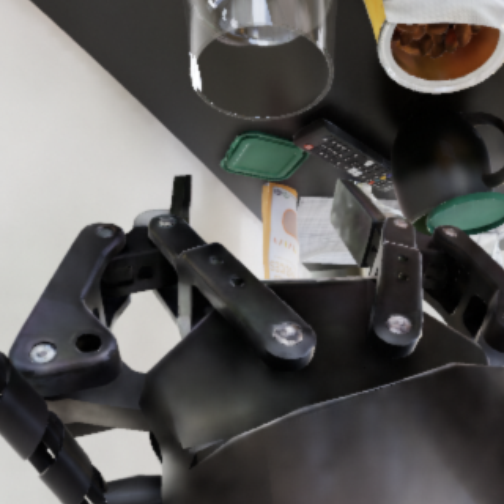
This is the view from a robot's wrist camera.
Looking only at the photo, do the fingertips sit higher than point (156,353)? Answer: yes
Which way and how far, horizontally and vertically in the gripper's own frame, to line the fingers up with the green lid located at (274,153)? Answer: right: 6.2 cm; down: 7.4 cm
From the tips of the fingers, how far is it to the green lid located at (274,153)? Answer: 27.2 cm
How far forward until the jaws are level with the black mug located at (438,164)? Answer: 11.8 cm
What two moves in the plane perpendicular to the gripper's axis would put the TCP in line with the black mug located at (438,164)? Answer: right: 18.0 cm; down: 3.0 cm
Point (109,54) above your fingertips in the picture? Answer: yes
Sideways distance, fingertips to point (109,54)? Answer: left: 10.1 cm
